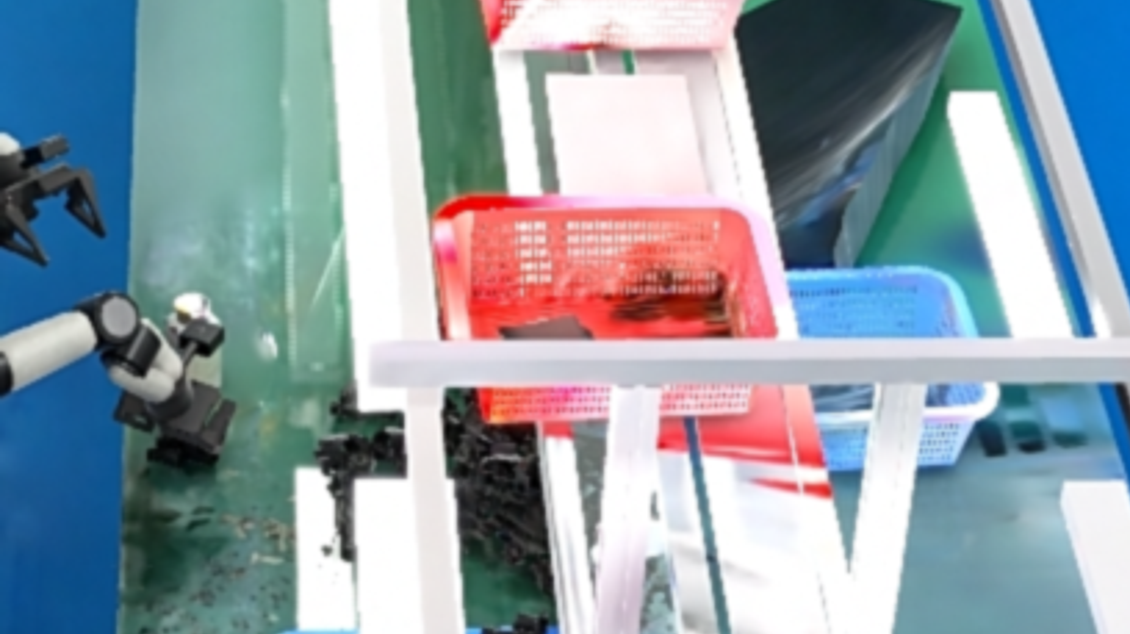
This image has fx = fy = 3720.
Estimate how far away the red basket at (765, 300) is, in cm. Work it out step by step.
Physical size ≈ 38.5 cm
Edges: (437, 268), (780, 268)
Size in pixels = 780 - 437 = 343 px
Distance from the camera = focal length * physical size / size in pixels = 3720 * 38.5 / 343 = 417.6 cm
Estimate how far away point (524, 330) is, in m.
4.144
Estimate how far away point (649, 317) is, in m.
4.299
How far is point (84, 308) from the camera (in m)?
4.242
